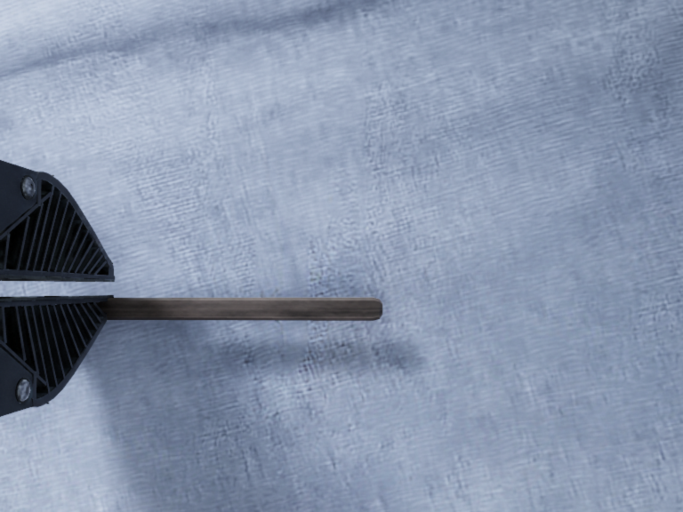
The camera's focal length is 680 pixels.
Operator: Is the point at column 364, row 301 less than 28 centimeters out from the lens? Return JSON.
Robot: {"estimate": true}
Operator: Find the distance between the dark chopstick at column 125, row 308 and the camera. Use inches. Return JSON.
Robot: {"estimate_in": 7.3}
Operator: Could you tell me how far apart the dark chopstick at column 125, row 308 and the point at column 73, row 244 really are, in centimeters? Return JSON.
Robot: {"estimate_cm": 2.6}
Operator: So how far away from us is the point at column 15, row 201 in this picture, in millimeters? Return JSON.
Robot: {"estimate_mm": 144}
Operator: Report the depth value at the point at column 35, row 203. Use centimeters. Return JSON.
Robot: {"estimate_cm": 15.1}
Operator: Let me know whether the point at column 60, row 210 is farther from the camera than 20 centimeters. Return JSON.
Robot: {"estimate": false}
